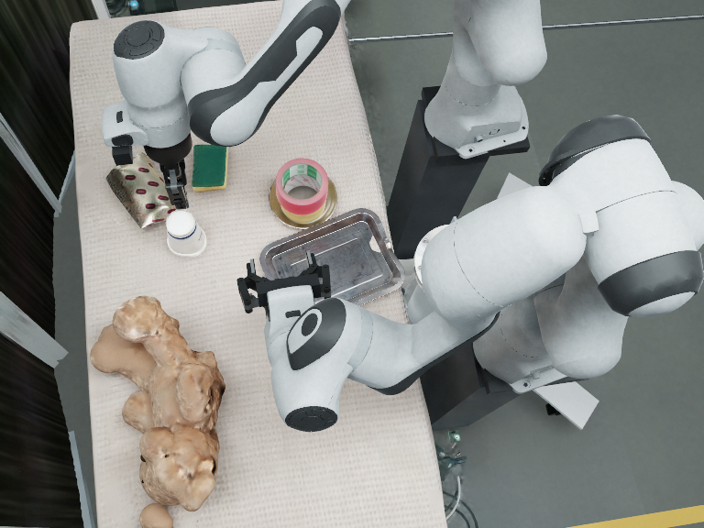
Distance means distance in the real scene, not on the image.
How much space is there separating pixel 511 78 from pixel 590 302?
43.8cm

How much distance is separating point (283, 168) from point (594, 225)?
778mm

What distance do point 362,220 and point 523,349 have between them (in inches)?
17.24

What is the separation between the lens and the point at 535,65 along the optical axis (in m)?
1.18

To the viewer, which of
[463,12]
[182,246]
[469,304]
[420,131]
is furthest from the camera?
[420,131]

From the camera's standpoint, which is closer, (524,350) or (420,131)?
(524,350)

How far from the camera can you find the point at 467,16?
4.030 feet

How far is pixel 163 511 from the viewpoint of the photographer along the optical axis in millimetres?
1214

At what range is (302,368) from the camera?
935mm

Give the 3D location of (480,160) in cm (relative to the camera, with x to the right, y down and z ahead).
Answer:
(28.6, -22.9, 159.7)

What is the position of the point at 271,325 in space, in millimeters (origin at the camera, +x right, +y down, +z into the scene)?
(-113, 87, 1014)

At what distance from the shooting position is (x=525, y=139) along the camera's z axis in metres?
1.54

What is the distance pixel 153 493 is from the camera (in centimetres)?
118.1

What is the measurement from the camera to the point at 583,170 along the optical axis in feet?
2.42

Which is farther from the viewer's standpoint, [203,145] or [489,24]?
[203,145]

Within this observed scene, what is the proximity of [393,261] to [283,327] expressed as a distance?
461 mm

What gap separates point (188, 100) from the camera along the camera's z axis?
0.98 metres
